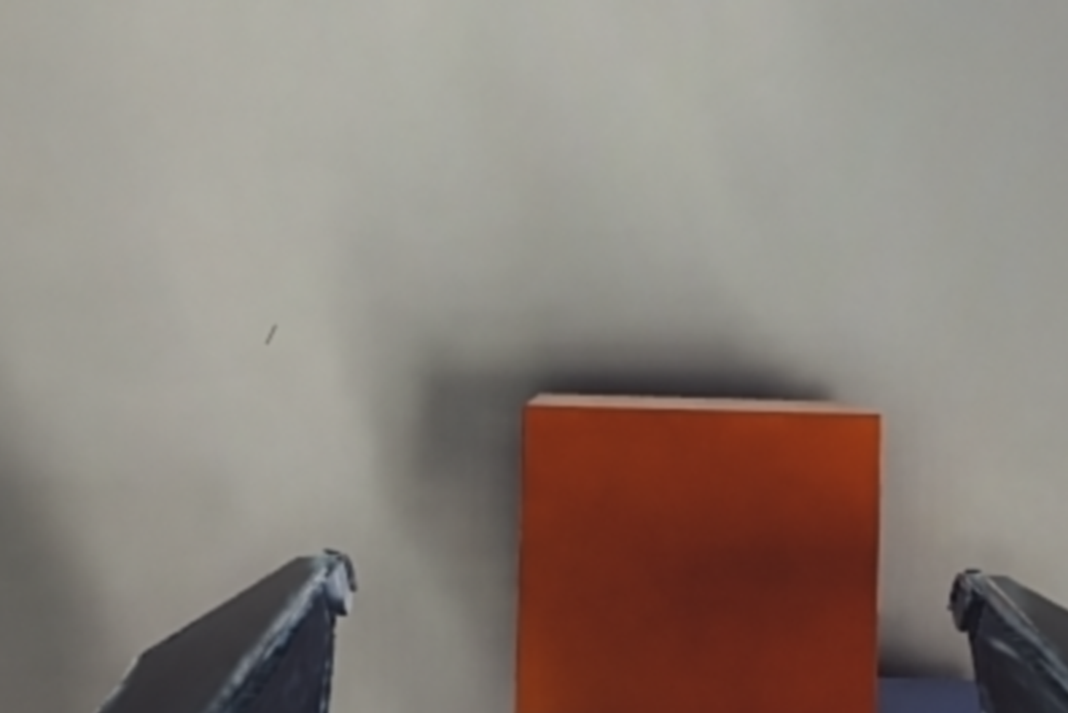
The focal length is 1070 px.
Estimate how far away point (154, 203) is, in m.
0.11
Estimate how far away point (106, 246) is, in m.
0.11
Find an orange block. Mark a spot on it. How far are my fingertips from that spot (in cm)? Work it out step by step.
Where the fingertips would meet: at (658, 585), depth ≈ 8.9 cm
Orange block: at (778, 520), depth ≈ 9.5 cm
Ahead = object depth - fingertip depth = 9.5 - 8.9 = 0.6 cm
Right of the fingertips ≈ 1.1 cm
Down from the fingertips ≈ -0.4 cm
Distance = sqrt(ahead^2 + right^2 + down^2) = sqrt(0.6^2 + 1.1^2 + (-0.4)^2) = 1.3 cm
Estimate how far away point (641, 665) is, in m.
0.10
